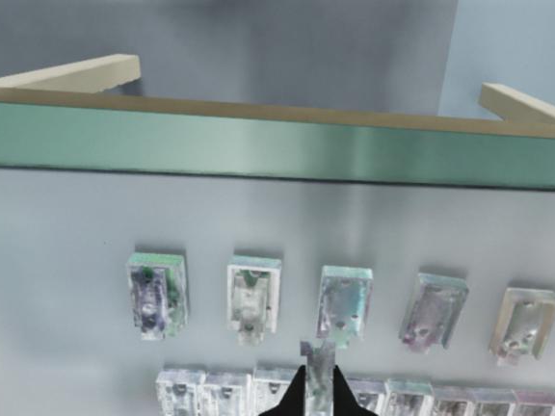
### what's the in-plane offset to the housing seen at column 432, row 306 from the tool tip's line
(in metres)
0.043 right and 0.015 up

### How far are the pincers' tips from the translucent housing seen at column 332, row 303? (in metres) Leave out the unit.
0.024

